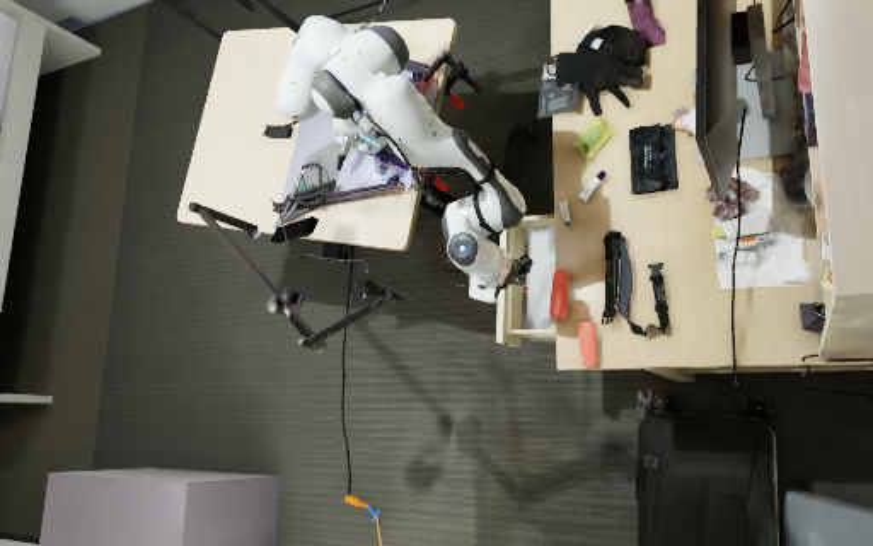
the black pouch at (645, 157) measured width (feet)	0.3
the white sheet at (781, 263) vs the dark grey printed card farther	dark grey printed card
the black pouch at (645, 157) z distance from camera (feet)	5.5
